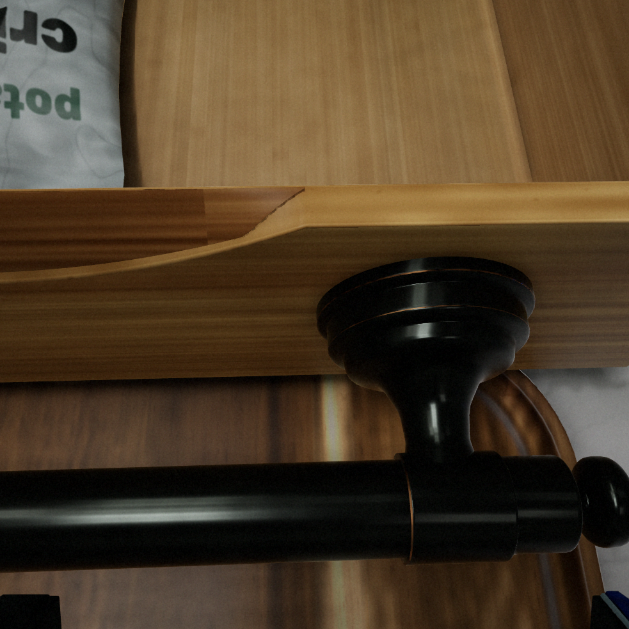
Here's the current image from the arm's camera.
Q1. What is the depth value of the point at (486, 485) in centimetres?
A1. 11.8

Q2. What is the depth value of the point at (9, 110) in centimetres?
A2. 20.3

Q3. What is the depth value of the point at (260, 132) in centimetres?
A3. 22.8

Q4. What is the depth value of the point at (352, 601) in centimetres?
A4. 19.3

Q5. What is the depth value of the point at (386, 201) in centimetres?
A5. 11.2

